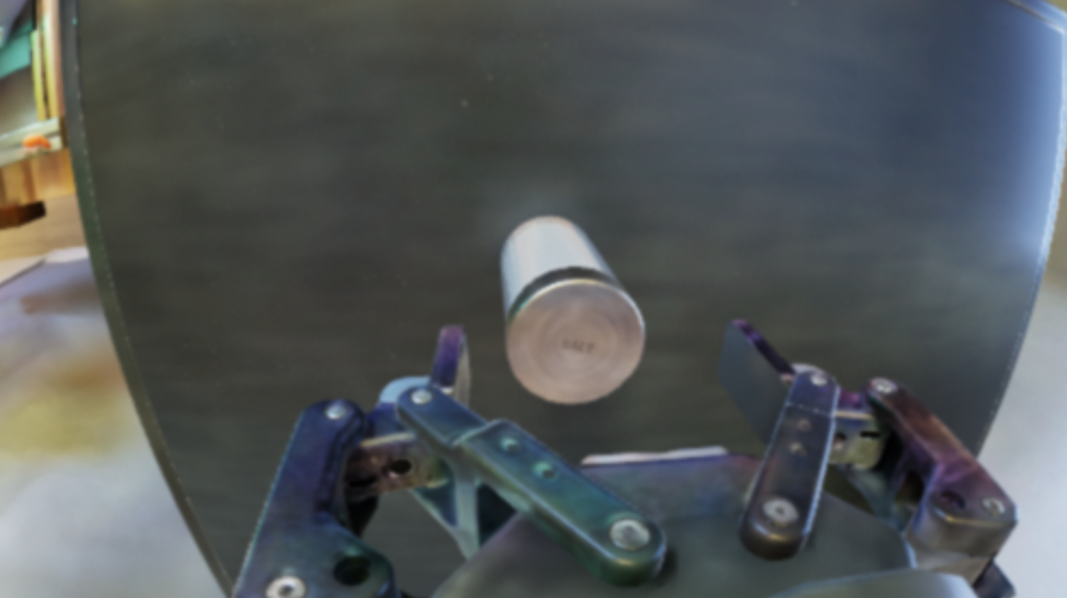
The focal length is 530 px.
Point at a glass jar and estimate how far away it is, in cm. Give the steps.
Location: (532, 258)
Edges: (501, 276), (591, 244)
Size in pixels = √((591 - 501)² + (276 - 244)²) = 96 px
Actual size ≈ 3.7 cm
Depth = focal length × actual size / size in pixels = 530 × 3.7 / 96 = 20.4 cm
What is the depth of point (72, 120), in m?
0.213
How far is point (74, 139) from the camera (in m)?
0.217
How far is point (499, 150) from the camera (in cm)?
22.9
